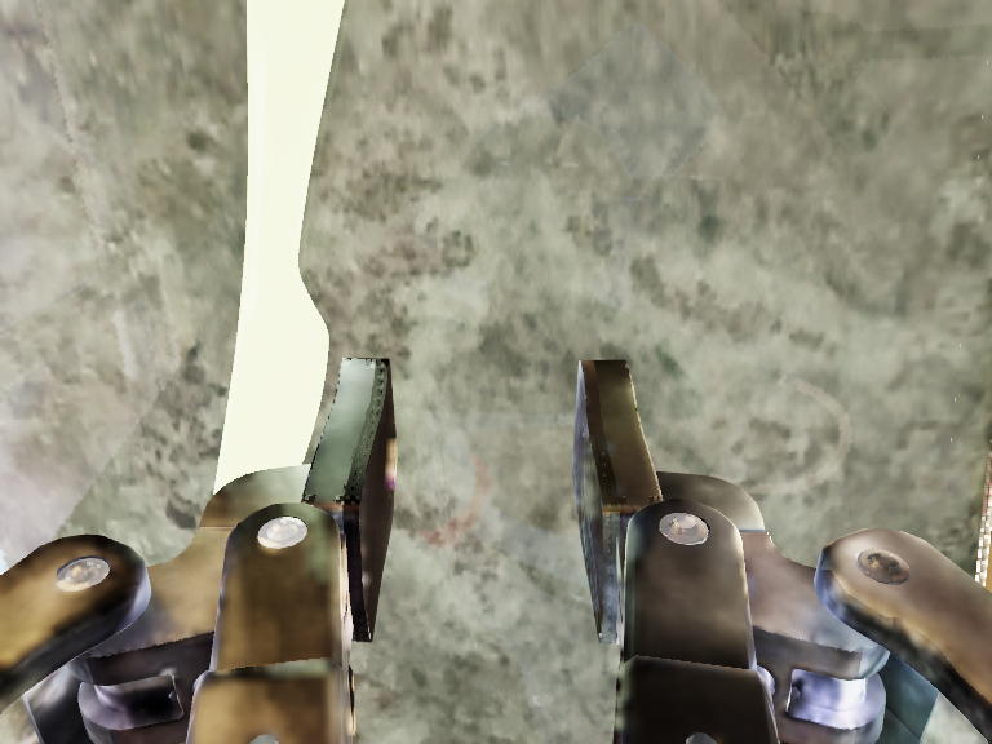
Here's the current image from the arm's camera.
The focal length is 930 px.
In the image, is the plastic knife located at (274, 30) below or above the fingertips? above
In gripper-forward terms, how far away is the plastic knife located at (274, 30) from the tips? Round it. about 0.06 m
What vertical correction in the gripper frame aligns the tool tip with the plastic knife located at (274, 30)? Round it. 0.04 m up
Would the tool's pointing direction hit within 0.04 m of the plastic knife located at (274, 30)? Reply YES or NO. NO
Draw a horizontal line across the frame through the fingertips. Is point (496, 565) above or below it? below
